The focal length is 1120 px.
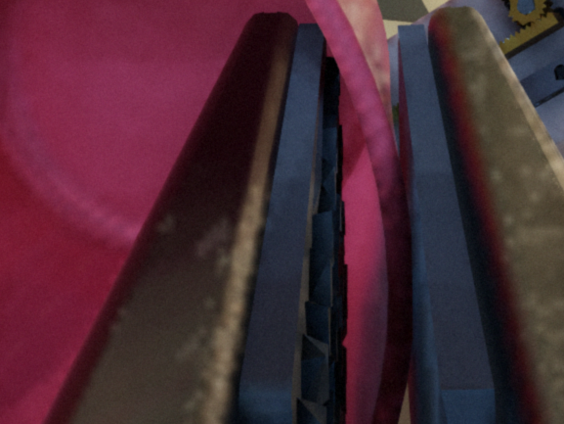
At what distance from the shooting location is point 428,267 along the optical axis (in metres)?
0.050

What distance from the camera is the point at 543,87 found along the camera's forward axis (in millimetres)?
278

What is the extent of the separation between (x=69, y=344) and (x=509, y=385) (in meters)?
0.099

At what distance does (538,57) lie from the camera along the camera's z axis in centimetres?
28.4

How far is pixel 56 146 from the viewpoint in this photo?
0.155 metres

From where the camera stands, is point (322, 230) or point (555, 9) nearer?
point (322, 230)

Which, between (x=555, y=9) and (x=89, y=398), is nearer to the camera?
(x=89, y=398)

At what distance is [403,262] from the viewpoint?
0.068 m

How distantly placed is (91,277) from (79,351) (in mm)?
104

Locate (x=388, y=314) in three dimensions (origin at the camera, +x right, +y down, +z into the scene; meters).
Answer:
(0.007, 0.006, 0.069)

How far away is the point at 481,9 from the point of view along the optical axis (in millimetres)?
292

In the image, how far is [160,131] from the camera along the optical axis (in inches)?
5.97

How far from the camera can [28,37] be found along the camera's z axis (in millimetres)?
151

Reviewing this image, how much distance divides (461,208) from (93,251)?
0.101 m

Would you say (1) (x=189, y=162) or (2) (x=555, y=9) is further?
(2) (x=555, y=9)

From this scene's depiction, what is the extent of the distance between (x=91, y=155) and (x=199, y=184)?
0.100 metres

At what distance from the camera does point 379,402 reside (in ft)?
0.233

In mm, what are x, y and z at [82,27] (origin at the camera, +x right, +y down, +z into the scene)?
(-26, -24, 149)

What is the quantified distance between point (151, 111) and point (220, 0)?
1.8cm

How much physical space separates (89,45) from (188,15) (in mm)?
14

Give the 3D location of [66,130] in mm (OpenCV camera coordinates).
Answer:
(-29, -11, 154)
